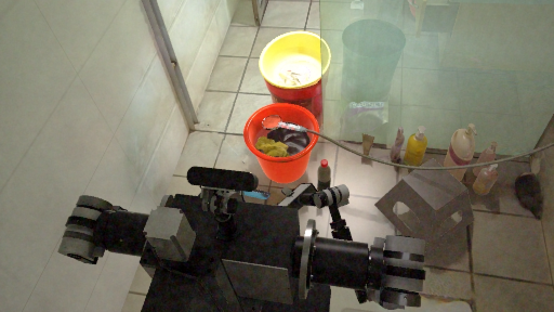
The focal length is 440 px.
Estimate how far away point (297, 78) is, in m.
2.04
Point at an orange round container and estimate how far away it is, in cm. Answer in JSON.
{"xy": [295, 113], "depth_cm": 206.0}
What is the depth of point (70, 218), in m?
1.23
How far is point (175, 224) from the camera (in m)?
0.70
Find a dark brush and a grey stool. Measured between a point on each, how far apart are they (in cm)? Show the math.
Dark brush: pixel (531, 200), depth ≈ 193.4 cm
Grey stool: pixel (416, 192), depth ≈ 177.4 cm
Offset in the image plane ≈ 55.9 cm
Depth offset = 193.4 - 177.4 = 16.0 cm
Straight-line distance = √(offset in the image plane² + depth offset²) = √(55.9² + 16.0²) = 58.1 cm
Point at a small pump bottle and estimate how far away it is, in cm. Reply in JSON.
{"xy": [489, 177], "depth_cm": 190.2}
